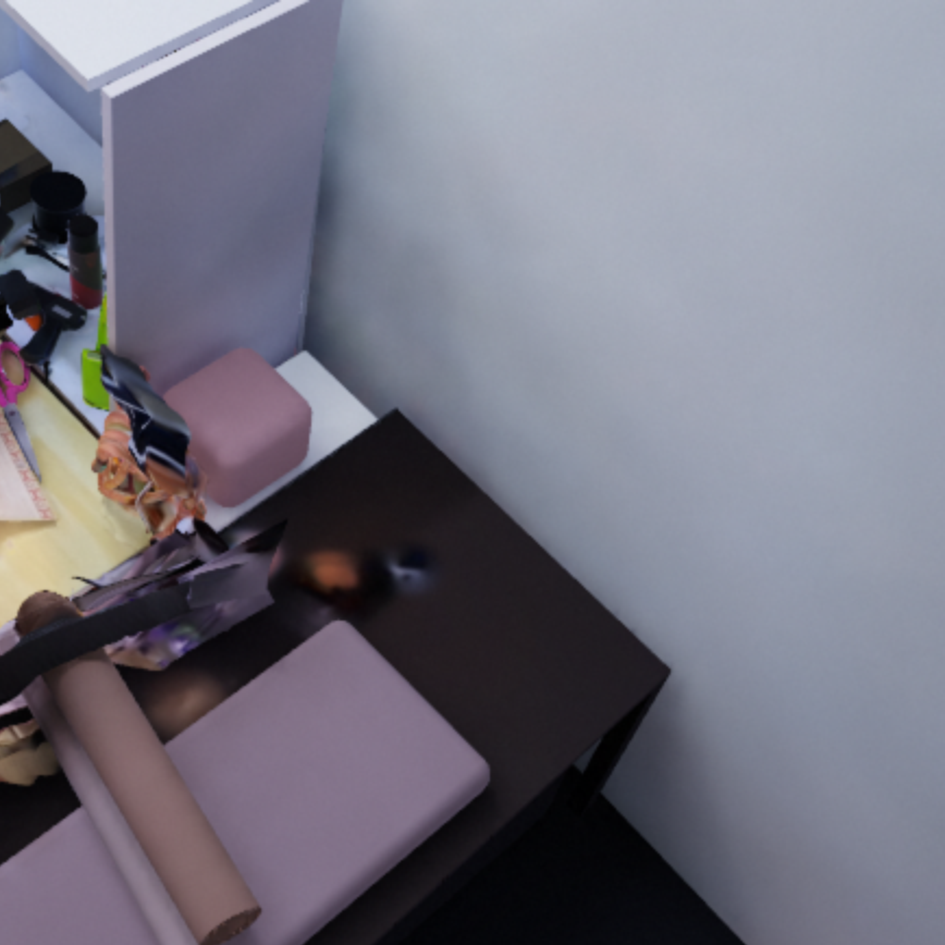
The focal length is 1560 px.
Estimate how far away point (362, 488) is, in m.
2.088
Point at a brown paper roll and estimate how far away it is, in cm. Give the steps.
Position in the image: (183, 839)
Edge pixels: (69, 659), (235, 936)
Span in the image = √((235 - 69)² + (936 - 659)²) = 323 px
True span ≈ 35.3 cm
Distance = focal length × true span / span in the image = 1560 × 35.3 / 323 = 170.5 cm
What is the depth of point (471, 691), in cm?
196.7
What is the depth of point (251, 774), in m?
1.794
